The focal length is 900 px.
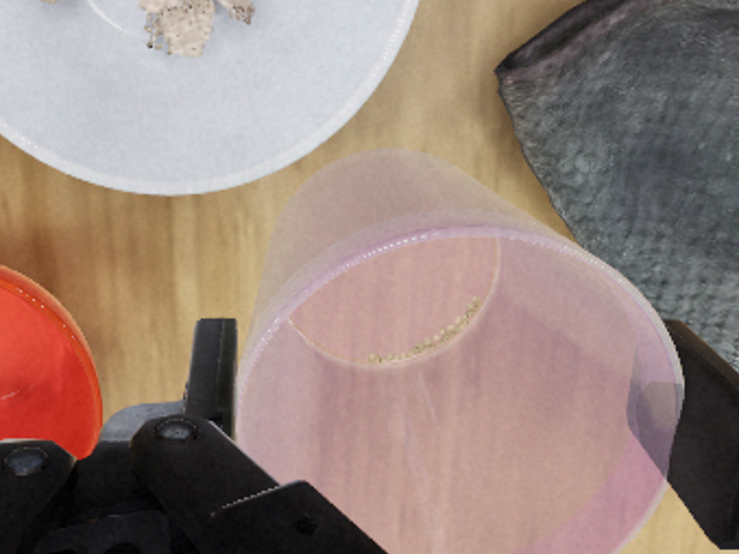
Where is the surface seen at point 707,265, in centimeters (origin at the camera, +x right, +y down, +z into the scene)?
(12.2, -0.5, 34.5)

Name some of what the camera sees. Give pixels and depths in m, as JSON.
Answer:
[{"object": "food", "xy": [188, 29], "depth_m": 0.305}]

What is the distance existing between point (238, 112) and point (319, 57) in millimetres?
32

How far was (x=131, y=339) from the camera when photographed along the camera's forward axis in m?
0.354

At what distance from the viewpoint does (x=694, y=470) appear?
0.148 metres

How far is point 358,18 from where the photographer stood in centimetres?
28.4

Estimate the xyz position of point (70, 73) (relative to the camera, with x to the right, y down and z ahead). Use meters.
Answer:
(-0.100, -0.068, 0.292)

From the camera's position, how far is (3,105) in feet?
0.883

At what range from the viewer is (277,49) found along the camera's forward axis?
1.000 ft

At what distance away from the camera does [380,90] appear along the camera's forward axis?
1.077 feet

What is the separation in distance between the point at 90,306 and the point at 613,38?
0.213 metres

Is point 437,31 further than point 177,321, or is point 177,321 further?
point 177,321

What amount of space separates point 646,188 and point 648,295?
4.2cm

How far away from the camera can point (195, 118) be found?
29.9 centimetres

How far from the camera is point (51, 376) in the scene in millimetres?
349

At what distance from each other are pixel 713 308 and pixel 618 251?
4.2 cm
